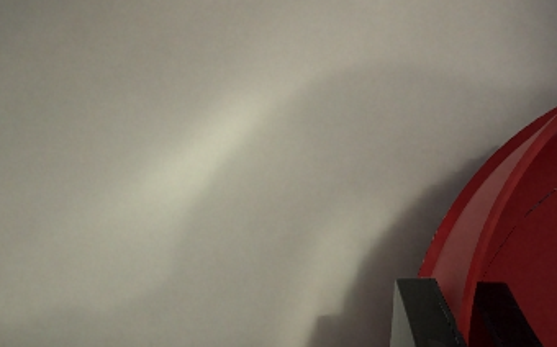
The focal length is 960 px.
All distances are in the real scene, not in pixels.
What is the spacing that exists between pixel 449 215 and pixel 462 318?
49mm

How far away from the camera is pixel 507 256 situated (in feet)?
0.668

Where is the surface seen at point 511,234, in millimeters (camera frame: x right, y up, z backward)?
(49, -13, -205)

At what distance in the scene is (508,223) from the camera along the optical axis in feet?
0.672

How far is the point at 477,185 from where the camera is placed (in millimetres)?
193

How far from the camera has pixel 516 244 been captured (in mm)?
204

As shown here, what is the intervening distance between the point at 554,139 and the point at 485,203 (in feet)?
0.172

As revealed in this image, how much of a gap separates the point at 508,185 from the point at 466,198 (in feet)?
0.143

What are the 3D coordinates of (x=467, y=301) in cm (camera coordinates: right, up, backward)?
(2.8, -1.9, -14.6)

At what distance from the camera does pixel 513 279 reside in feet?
0.665

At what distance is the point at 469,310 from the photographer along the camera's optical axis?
0.146m

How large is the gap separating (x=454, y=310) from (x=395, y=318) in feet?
0.053

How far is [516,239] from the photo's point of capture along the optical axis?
20.4 centimetres

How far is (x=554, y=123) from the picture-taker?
151 millimetres

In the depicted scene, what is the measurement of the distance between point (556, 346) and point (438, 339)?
67mm

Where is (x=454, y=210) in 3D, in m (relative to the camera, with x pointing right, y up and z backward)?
(0.035, -0.007, -0.192)

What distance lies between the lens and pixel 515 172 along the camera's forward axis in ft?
0.491
